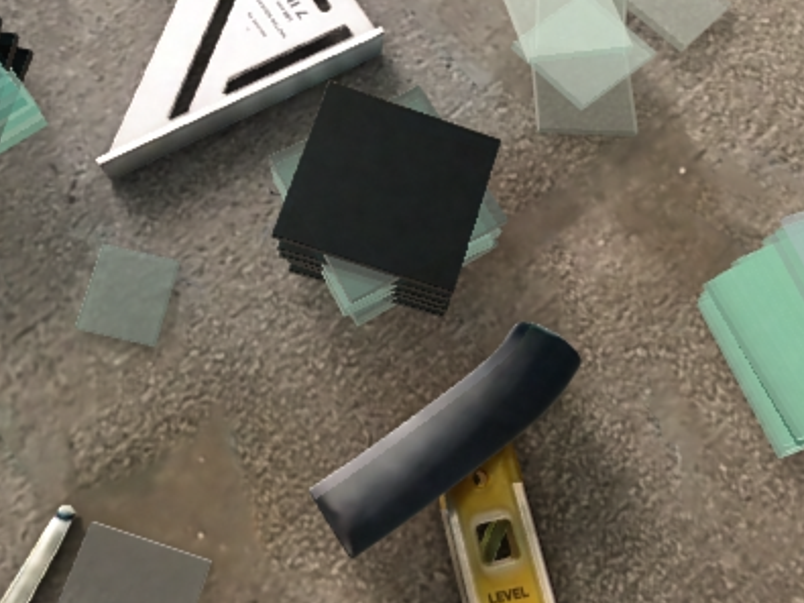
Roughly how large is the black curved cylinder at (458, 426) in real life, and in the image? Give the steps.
Actual span: about 14.5 cm
Opposite edges: (331, 528), (566, 340)
Apparent span = sqrt((566 - 331)^2 + (528 - 340)^2) = 301 px
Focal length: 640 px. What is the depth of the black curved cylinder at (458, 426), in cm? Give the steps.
Distance from the camera = focal length * actual span / apparent span = 640 * 14.5 / 301 = 30.8 cm
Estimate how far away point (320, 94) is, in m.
0.412
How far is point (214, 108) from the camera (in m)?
0.386
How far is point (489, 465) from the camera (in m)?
0.333
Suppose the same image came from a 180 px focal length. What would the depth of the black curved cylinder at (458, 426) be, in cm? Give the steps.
Distance from the camera = focal length * actual span / apparent span = 180 * 14.5 / 301 = 8.7 cm
